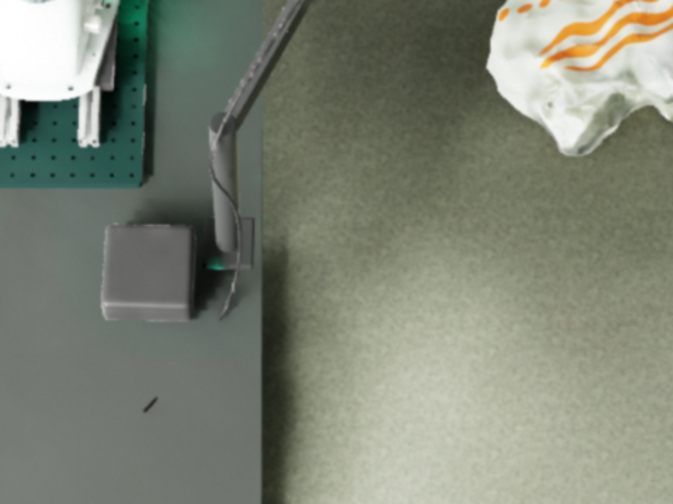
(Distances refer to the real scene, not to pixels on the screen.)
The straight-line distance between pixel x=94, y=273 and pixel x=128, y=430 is 0.2 metres.
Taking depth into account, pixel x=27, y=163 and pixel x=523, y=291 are 1.2 metres apart.
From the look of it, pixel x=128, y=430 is 2.6 metres from the camera.
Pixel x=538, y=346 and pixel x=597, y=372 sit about 0.1 metres from each other.
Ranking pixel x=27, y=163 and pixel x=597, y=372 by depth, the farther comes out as pixel x=597, y=372.
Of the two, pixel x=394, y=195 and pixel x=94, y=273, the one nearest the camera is pixel x=94, y=273.
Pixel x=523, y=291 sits 3.7 metres from the camera.
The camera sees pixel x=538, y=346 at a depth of 3.6 metres.
